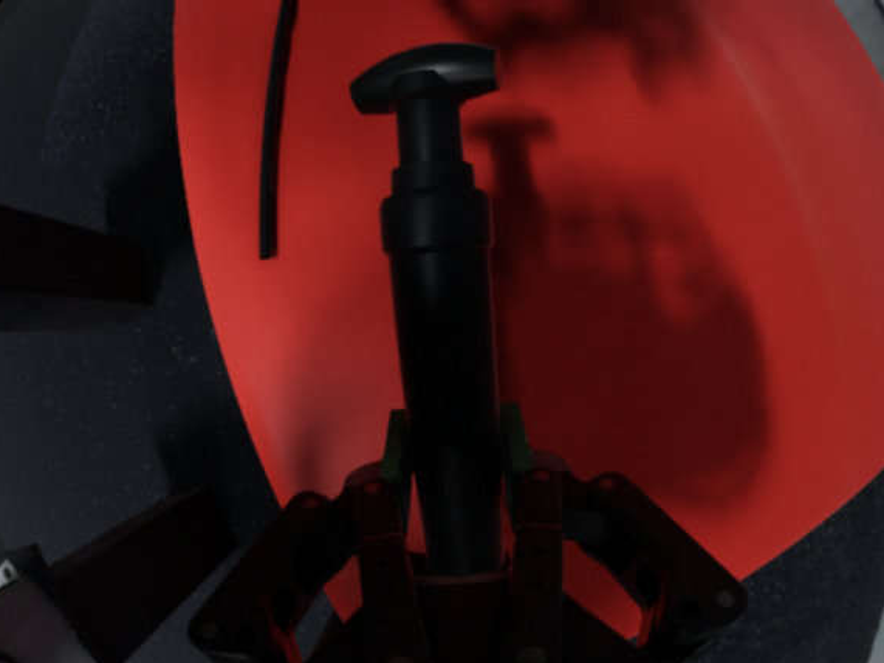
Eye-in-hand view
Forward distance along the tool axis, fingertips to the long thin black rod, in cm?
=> 16.1cm.
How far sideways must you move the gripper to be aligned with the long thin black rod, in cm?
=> Left: 11.3cm.
